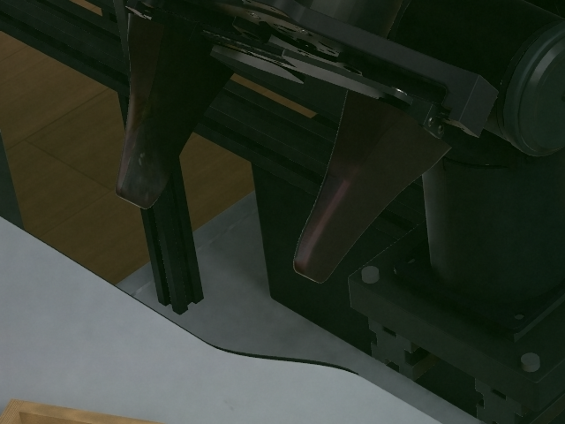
* **the point at [231, 215] depth value:** 1.7 metres
* **depth at the point at [265, 402]:** 0.9 metres
* **the point at [117, 39] depth estimate:** 1.2 metres
* **foreground pick, the point at [49, 214] vs the point at [273, 87]:** the point at [273, 87]
